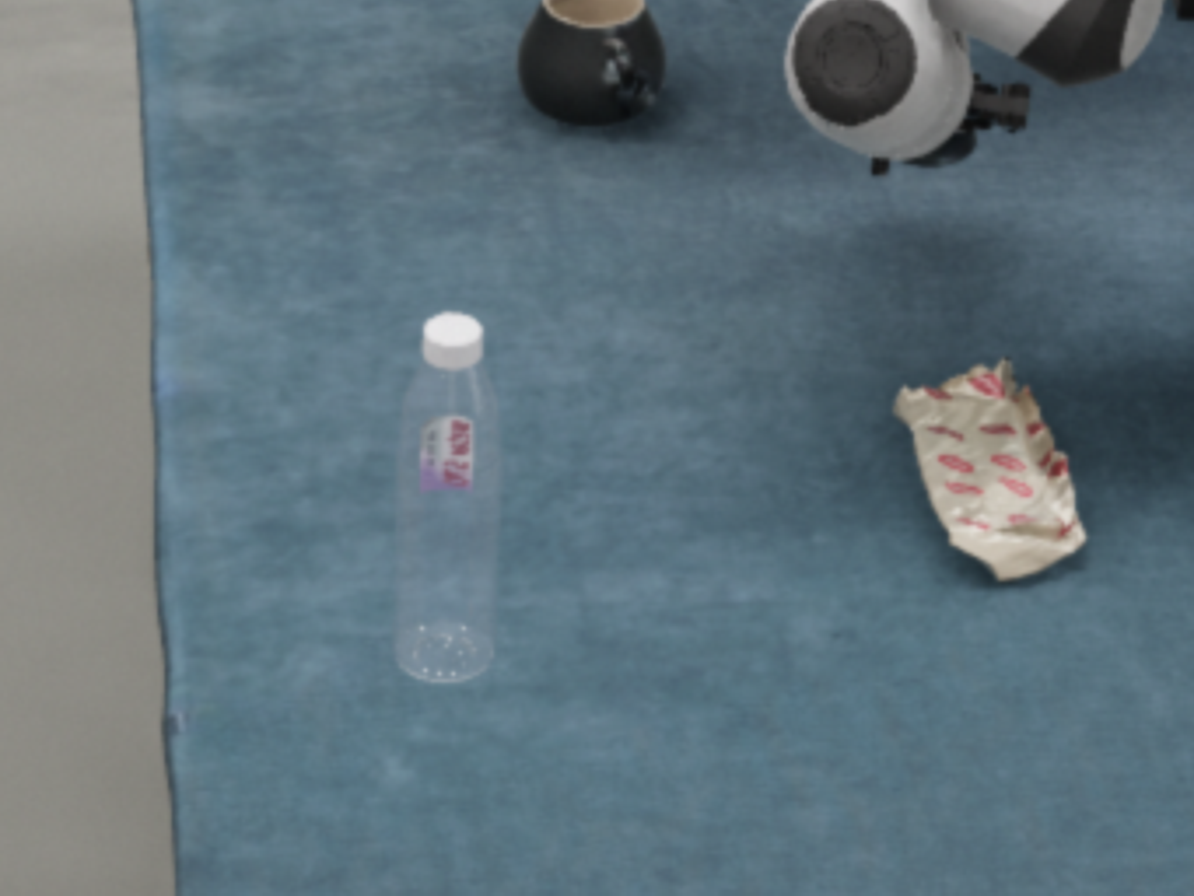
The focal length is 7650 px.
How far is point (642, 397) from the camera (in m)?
4.36
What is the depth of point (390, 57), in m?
4.66
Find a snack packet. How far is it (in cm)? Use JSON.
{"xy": [961, 421], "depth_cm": 430.8}
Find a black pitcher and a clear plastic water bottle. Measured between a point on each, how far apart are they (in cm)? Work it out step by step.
Black pitcher: pixel (621, 75), depth ≈ 453.8 cm
Clear plastic water bottle: pixel (432, 572), depth ≈ 408.6 cm
Gap across the image ≈ 28.4 cm
Depth gap = 453.8 - 408.6 = 45.2 cm
Straight-line distance = √(gap across the image² + depth gap²) = √(28.4² + 45.2²) = 53.4 cm
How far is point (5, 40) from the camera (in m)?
6.06
